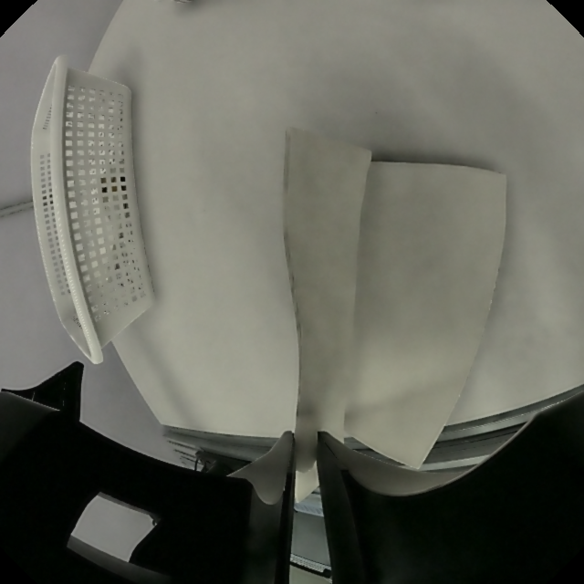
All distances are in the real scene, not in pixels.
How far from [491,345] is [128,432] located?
72.4 cm

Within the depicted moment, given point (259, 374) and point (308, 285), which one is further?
point (259, 374)

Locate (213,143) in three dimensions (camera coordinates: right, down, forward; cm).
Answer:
(-6.3, -11.9, 18.5)

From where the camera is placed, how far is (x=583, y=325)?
0.09m

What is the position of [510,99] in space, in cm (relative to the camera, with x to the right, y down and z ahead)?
(11.2, -9.9, 7.8)

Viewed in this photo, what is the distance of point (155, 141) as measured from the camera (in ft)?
0.73

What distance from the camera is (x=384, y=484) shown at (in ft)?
0.13

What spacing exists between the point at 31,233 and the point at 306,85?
0.79 meters

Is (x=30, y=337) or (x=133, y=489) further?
(x=30, y=337)

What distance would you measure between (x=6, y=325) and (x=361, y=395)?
2.442ft

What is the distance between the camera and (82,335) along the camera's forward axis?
0.905ft

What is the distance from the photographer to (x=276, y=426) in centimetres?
26.5

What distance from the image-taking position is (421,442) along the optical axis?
0.15 m

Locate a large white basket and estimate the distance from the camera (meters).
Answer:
(98, 332), 0.220 meters

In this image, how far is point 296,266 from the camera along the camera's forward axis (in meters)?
0.08

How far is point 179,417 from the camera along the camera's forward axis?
428mm

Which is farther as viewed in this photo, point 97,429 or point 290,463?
point 97,429

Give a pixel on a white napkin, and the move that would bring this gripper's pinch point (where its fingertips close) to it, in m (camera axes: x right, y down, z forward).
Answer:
[346,224], offset (0.015, -0.085, -0.007)

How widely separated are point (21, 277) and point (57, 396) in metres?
0.49
